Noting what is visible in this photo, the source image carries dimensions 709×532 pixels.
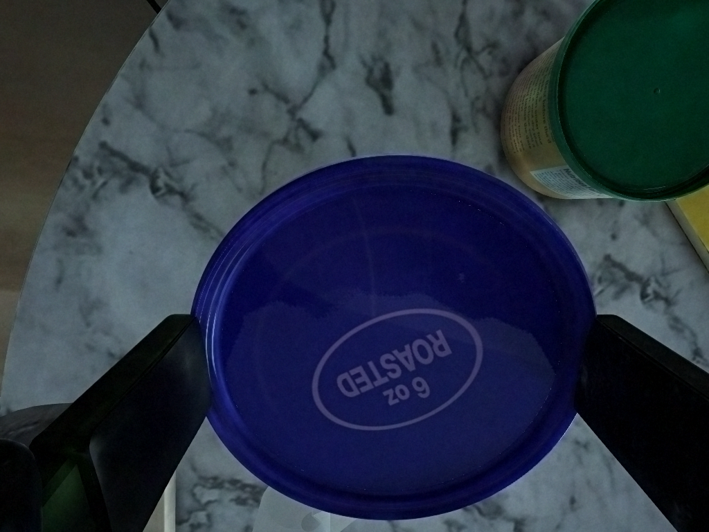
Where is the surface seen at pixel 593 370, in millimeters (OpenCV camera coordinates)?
(48, 21, 76)

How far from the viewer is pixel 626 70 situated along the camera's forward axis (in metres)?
0.150

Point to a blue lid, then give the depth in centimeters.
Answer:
(435, 335), 8.1 centimeters

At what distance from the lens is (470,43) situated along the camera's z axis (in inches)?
8.23

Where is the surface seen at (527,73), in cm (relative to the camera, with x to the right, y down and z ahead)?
(8.8, -9.8, 19.5)

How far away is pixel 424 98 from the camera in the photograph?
0.698 ft

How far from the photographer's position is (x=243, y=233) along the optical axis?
0.236 feet

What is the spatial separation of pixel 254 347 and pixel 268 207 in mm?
32

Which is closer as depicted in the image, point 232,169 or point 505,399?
point 505,399

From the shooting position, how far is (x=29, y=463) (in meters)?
0.039

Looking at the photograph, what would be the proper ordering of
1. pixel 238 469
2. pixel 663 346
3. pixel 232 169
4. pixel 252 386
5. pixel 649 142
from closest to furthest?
pixel 663 346 < pixel 252 386 < pixel 649 142 < pixel 232 169 < pixel 238 469

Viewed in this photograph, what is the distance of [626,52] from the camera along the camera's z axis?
0.489 ft

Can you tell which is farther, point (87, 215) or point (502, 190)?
point (87, 215)

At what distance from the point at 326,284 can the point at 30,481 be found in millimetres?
51

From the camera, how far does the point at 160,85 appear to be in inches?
8.15

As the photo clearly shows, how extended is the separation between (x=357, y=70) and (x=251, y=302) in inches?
6.89

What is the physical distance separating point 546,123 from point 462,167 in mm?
128

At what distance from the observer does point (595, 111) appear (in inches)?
5.99
